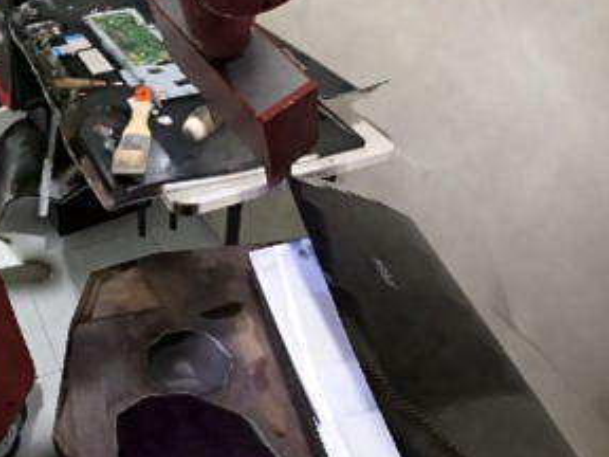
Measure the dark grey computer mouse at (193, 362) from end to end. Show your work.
Physical size ≈ 10.1 cm
Edge pixels: (146, 356), (232, 367)
Apparent size = √((232 - 146)² + (367 - 356)²) = 87 px
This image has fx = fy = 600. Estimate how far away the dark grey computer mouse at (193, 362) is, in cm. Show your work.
Distance = focal length × physical size / apparent size = 600 × 10.1 / 87 = 69.7 cm
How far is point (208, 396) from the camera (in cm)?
65.9
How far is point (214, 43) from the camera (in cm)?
34.9
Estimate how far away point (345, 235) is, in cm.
68.2
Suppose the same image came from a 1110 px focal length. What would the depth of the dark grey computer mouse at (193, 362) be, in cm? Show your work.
Distance = focal length × physical size / apparent size = 1110 × 10.1 / 87 = 128.9 cm
